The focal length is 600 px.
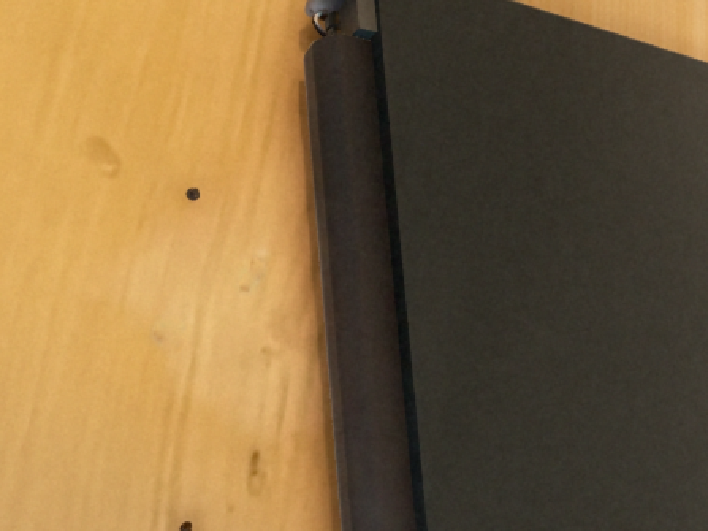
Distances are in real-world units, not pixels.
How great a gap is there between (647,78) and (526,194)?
3.69 inches

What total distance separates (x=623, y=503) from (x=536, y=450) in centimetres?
4.5

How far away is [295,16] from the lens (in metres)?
0.203

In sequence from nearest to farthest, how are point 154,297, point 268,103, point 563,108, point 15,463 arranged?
point 15,463 < point 154,297 < point 268,103 < point 563,108

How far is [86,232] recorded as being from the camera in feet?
0.534

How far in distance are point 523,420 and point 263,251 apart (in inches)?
3.77

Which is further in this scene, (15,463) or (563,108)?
(563,108)

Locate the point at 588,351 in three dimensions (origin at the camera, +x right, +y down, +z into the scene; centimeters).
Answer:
(8.1, 3.0, 20.0)

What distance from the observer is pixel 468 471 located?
168 mm

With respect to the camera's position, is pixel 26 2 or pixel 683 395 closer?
pixel 26 2

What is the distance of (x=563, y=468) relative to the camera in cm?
18.6

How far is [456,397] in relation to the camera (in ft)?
0.560

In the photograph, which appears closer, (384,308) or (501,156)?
(384,308)

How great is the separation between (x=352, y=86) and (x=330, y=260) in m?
0.052

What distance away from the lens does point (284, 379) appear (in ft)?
0.592

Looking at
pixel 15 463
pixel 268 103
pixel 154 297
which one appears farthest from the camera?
pixel 268 103

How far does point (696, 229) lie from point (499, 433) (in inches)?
5.40

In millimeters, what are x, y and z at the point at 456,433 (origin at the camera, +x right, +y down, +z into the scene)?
(30, 48, 169)

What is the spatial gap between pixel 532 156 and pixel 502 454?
0.324 ft

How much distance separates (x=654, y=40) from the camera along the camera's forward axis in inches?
11.72

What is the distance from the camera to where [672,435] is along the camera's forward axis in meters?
0.216

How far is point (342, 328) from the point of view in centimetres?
16.9

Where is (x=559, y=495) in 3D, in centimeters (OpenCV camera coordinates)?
(6.5, 7.3, 18.4)
